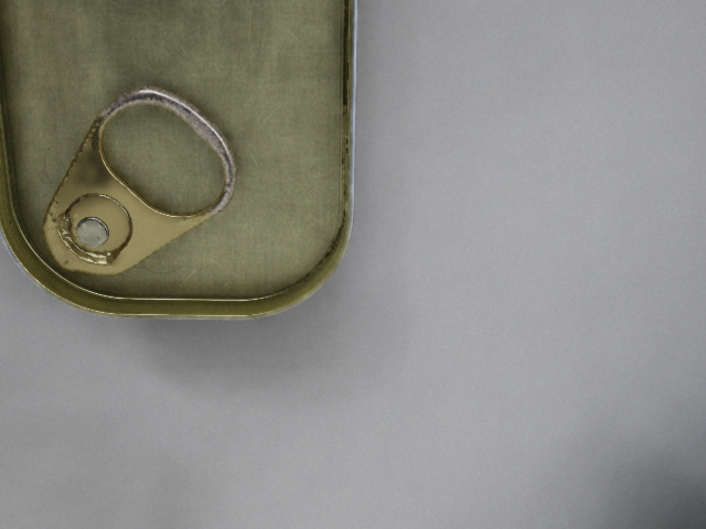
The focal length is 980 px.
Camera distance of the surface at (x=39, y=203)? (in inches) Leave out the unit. 6.1
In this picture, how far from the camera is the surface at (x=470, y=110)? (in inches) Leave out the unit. 7.7
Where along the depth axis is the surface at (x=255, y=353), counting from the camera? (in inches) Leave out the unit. 8.5
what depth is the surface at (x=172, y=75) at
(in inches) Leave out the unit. 5.7
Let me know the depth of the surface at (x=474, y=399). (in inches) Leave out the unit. 8.7
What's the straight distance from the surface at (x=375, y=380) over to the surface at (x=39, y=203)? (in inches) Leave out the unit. 3.6
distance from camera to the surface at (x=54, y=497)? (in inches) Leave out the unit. 9.1
